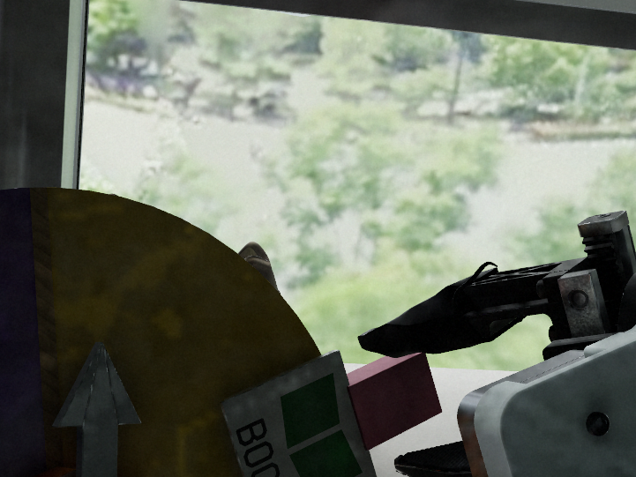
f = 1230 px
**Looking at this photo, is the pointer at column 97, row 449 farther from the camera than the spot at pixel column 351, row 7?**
no

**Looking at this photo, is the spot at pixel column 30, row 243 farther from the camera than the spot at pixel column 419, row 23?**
no

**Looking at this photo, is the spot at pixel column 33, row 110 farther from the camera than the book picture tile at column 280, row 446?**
yes

